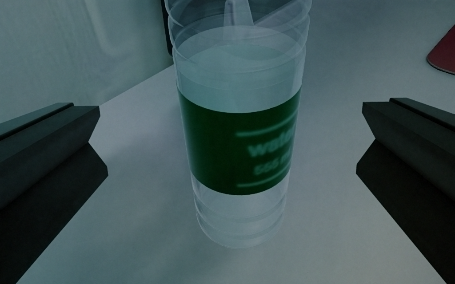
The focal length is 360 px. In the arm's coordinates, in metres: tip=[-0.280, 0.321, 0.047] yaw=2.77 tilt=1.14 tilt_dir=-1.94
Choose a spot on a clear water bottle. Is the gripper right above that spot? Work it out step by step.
Clear water bottle: pixel (246, 201)
Going straight down, the gripper lands: below the image
Error right in the image ~ 0.006 m
Error up in the image ~ 0.035 m
Image right, in the arm's axes = (cos(yaw), sin(yaw)) = (cos(2.77), sin(2.77)) = (-0.932, 0.363)
Image up, in the arm's axes = (-sin(yaw), cos(yaw)) = (-0.363, -0.932)
Move = error right * image right + error up * image up = 0.006 * (-0.932, 0.363) + 0.035 * (-0.363, -0.932) = (-0.018, -0.030) m
New position = tip + move = (-0.280, 0.321) + (-0.018, -0.030) = (-0.298, 0.291) m
Length of the move = sqrt((-0.018)**2 + (-0.030)**2) = 0.035 m
Lined up (within 0.02 m)? 0.035 >= 0.02, so no
